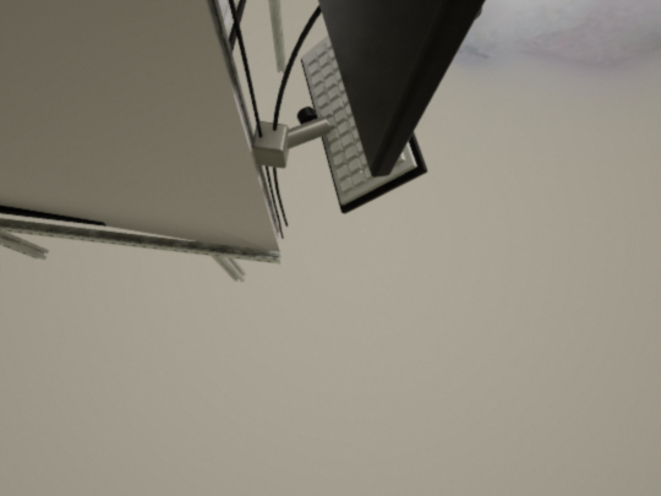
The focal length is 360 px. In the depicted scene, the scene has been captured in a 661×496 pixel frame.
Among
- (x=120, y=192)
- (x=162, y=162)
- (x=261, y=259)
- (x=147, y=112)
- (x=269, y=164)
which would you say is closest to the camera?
(x=147, y=112)

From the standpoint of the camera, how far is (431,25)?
137 mm

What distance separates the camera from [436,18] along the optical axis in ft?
0.436

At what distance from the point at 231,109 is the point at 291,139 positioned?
0.316ft

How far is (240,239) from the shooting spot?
2.468 ft

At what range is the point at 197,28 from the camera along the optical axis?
273 millimetres

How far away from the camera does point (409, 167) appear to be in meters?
0.393

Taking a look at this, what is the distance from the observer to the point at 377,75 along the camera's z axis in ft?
0.643

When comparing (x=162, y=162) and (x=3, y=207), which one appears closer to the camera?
(x=162, y=162)

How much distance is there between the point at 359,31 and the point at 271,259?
0.602 m

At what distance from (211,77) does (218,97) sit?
24mm

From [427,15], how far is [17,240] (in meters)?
1.677

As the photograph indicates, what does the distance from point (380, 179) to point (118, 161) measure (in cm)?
36.0

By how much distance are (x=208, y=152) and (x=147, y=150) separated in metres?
0.085

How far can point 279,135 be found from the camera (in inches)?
16.79

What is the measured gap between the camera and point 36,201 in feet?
2.407

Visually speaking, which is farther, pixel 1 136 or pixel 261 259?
pixel 261 259

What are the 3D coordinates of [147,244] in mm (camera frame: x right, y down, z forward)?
(-378, -9, 775)

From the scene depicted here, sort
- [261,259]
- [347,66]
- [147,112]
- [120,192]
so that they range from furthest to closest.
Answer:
[261,259] → [120,192] → [147,112] → [347,66]

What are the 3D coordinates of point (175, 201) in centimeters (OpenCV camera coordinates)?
(-25.5, -7.8, 61.4)

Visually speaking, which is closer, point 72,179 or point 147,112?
point 147,112

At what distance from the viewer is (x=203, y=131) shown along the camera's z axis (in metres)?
0.402

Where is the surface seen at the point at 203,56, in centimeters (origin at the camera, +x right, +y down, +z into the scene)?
(-10.2, -15.6, 29.9)
